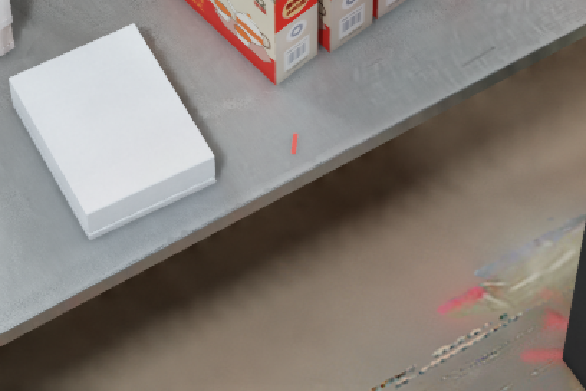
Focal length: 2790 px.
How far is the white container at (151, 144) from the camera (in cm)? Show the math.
Physical span ≈ 27.4 cm
Edge pixels: (69, 51), (157, 208)
Apparent span = √((157 − 69)² + (208 − 51)²) = 180 px
Distance from the camera = focal length × physical span ÷ apparent span = 2790 × 27.4 ÷ 180 = 424.7 cm
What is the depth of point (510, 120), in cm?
512.1
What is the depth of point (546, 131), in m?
5.110
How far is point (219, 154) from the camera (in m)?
4.142
